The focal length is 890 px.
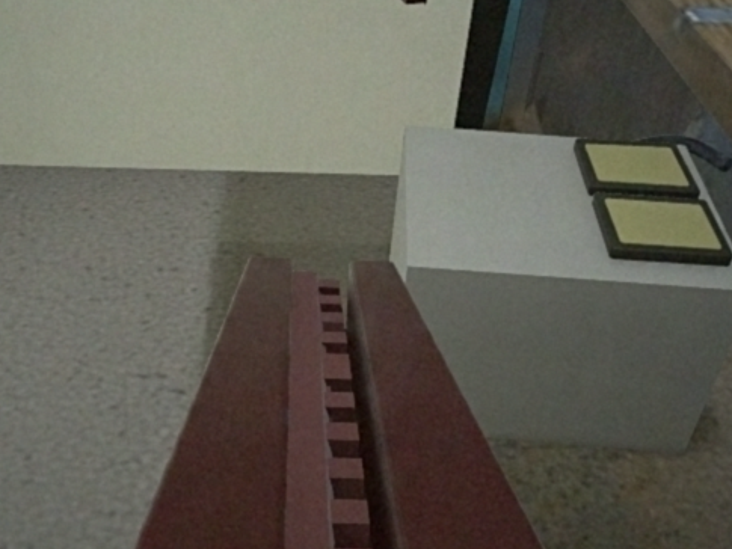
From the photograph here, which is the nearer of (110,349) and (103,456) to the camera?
(103,456)

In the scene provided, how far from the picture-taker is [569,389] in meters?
1.311

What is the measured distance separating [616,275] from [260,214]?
2.716ft

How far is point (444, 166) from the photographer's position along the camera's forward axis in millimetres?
1394

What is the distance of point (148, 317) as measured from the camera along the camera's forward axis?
153.4 centimetres

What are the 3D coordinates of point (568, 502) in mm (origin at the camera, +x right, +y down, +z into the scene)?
(285, 325, 1292)

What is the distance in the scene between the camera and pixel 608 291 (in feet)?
3.940

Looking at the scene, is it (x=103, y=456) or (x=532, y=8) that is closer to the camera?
(x=103, y=456)

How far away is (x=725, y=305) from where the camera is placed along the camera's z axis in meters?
1.210

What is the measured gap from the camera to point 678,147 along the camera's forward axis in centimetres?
149.4

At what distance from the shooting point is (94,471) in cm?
125.9

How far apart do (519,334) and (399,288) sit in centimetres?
120.0

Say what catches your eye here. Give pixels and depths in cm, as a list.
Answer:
- white rectangular box (608, 261): 122.4 cm

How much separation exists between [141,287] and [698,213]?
36.74 inches

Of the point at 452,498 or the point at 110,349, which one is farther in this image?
the point at 110,349

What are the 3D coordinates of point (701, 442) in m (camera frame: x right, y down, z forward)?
(0.510, 0.258, 1.408)

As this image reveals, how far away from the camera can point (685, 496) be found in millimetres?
1320

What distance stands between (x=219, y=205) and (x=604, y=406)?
0.884 meters
